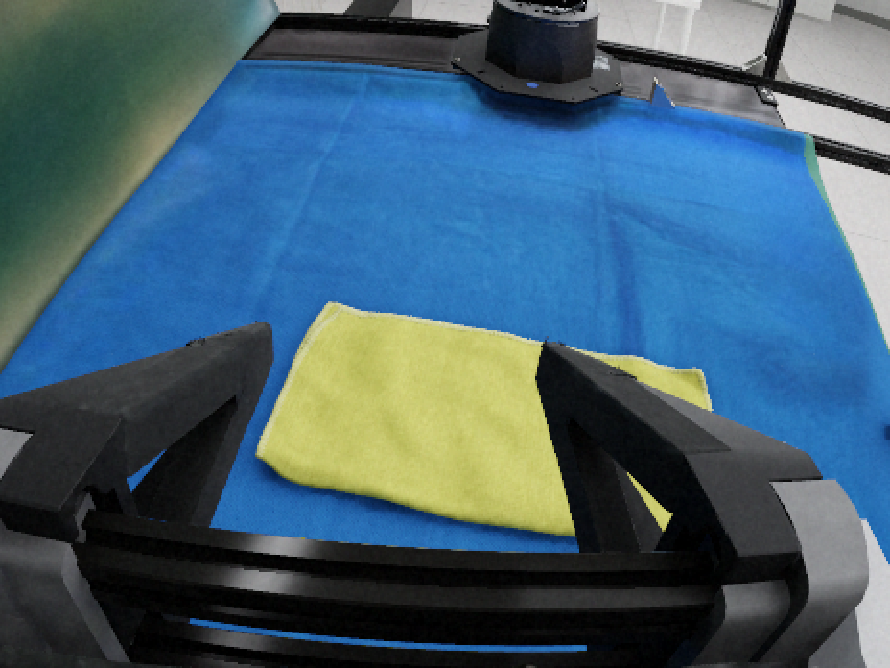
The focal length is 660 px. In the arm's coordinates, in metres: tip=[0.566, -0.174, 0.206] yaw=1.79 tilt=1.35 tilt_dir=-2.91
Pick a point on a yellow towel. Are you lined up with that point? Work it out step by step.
Yellow towel: pixel (376, 379)
Going straight down, the gripper lands at: (400, 627)
Error right in the image ≈ -0.025 m
Error up in the image ≈ 0.163 m
Image right, in the arm's axes = (cos(yaw), sin(yaw)) = (cos(1.79), sin(1.79)) = (-0.217, 0.976)
Image up, in the arm's axes = (-sin(yaw), cos(yaw)) = (-0.976, -0.217)
Move = error right × image right + error up × image up = -0.025 × (-0.217, 0.976) + 0.163 × (-0.976, -0.217) = (-0.154, -0.060) m
Target = tip + move = (0.566, -0.174) + (-0.154, -0.060) = (0.412, -0.234) m
Distance to move = √((-0.154)² + (-0.060)²) = 0.165 m
Lined up (within 0.02 m)? 0.165 ≥ 0.02, so no
